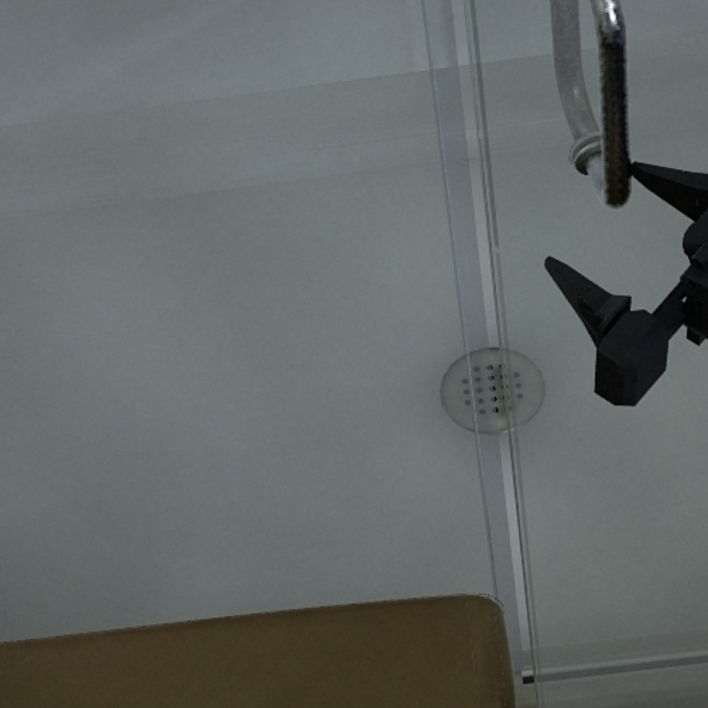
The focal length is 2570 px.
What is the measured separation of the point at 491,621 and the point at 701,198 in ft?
1.18

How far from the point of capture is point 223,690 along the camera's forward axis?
180.6cm

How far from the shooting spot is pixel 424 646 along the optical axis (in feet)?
5.95

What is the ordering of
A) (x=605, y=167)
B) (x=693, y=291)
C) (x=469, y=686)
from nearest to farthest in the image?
(x=693, y=291) → (x=605, y=167) → (x=469, y=686)

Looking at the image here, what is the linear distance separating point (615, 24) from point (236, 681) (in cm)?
55.5

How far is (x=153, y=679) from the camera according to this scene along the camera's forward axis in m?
1.82

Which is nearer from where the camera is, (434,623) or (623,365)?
(623,365)

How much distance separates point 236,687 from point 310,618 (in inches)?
2.90

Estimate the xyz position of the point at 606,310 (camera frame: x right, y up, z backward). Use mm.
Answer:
(157, 27, -1594)

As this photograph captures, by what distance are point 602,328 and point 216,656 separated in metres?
0.41

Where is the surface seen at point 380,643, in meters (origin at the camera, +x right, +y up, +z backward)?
(0.019, -0.204, -1.816)

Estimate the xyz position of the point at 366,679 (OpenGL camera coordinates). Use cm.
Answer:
(0.9, -22.7, -180.1)

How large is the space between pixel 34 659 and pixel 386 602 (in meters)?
0.25

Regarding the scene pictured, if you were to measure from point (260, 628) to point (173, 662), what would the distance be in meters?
0.07

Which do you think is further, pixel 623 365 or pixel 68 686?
pixel 68 686

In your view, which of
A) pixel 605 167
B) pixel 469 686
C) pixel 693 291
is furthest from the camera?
pixel 469 686

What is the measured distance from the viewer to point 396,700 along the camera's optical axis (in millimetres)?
1791

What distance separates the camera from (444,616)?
1825 mm

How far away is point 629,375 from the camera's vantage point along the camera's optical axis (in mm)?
1575

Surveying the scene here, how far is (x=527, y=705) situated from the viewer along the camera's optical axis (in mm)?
2533

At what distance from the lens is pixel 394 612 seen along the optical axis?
1830 mm

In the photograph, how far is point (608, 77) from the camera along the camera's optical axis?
1583 mm

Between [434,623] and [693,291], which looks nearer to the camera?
[693,291]
